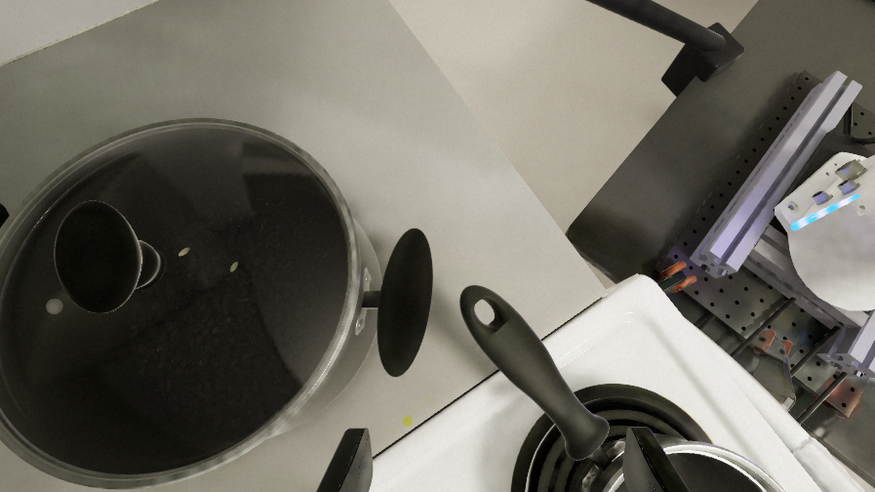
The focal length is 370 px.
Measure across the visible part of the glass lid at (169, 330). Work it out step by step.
Physical span ≈ 22.7 cm
Edge pixels: (169, 120), (169, 483)
Apparent span = 483 − 120 = 363 px
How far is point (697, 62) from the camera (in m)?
0.609
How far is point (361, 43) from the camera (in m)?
0.415
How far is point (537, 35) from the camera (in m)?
1.574
